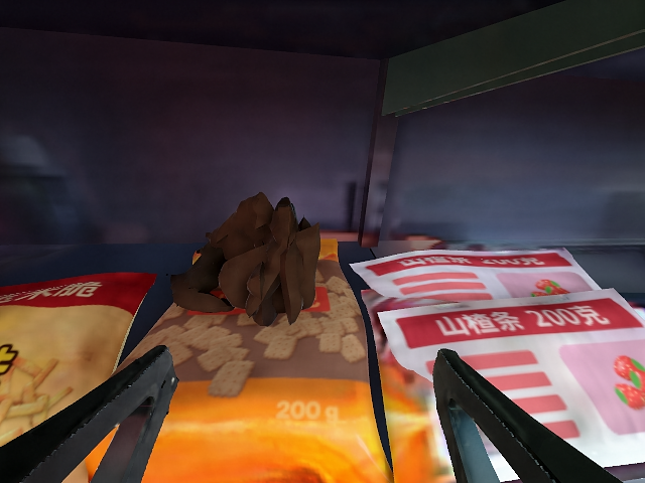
the spot at pixel x=65, y=397 observed depth (centimetres) ... 17.4
the spot at pixel x=292, y=349 distance from lens (centimetres) ... 21.5
z offset the spot at pixel x=194, y=271 from the spot at pixel x=471, y=343 (centimetres) ... 5.5
the spot at pixel x=475, y=270 distance from lens (centimetres) ... 30.1
